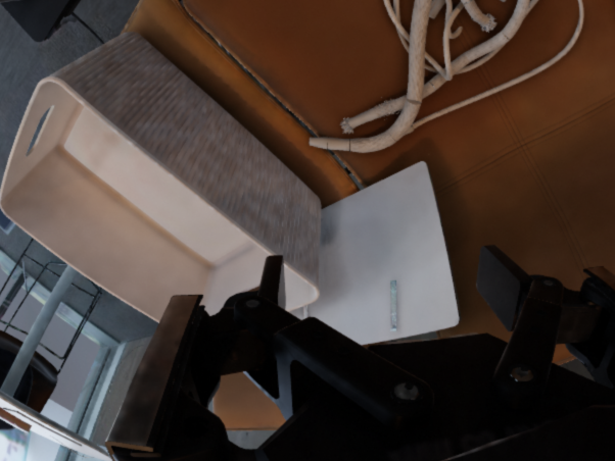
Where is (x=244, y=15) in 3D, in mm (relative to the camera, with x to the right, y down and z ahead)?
(-67, -231, 353)

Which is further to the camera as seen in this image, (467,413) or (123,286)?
(123,286)

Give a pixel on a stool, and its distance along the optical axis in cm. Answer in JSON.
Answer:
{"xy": [40, 366], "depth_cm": 142.3}

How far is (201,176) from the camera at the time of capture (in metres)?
0.352

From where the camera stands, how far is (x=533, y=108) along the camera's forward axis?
39.9cm

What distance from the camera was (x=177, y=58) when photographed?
39.1 cm

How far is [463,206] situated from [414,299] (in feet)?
0.476

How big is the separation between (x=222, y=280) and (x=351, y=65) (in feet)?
1.324

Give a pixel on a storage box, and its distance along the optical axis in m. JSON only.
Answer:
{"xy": [195, 206], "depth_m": 0.567}

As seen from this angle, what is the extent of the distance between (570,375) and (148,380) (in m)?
0.096

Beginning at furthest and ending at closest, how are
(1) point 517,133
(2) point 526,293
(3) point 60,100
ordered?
(1) point 517,133 → (3) point 60,100 → (2) point 526,293

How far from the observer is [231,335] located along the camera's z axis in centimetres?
10.5

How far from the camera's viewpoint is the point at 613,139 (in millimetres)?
337

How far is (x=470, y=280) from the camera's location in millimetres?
405

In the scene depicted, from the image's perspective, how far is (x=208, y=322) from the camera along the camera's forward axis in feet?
0.337

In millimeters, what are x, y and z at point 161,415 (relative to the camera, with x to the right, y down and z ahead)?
(-27, 36, 62)

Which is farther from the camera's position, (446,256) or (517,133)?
(517,133)

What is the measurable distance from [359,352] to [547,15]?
0.459 metres

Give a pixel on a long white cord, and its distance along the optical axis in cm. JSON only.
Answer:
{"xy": [440, 112], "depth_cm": 44.0}

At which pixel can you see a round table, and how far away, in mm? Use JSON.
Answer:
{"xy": [65, 280], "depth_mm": 1290}

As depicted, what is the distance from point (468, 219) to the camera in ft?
1.460
